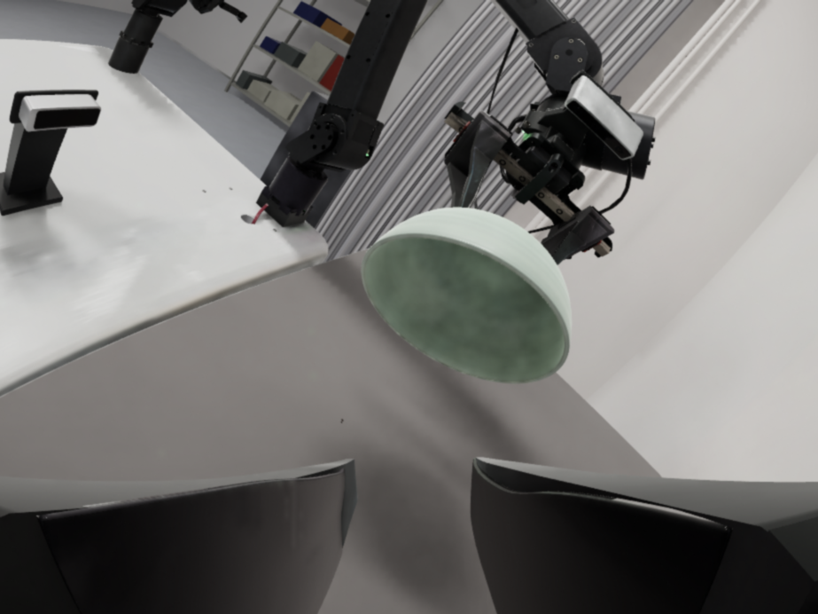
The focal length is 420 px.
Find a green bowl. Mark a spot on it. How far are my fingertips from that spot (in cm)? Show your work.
Where the fingertips would meet: at (410, 469), depth ~ 8.8 cm
Green bowl: at (436, 287), depth ~ 30.4 cm
Forward = object depth - fingertip depth = 30.4 - 8.8 = 21.6 cm
Right of the fingertips ~ 0.9 cm
Down from the fingertips ~ -6.6 cm
Straight-line distance = sqrt(forward**2 + right**2 + down**2) = sqrt(21.6**2 + 0.9**2 + (-6.6)**2) = 22.6 cm
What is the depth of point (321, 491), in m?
0.061
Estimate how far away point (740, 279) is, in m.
1.017
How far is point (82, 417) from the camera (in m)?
0.184
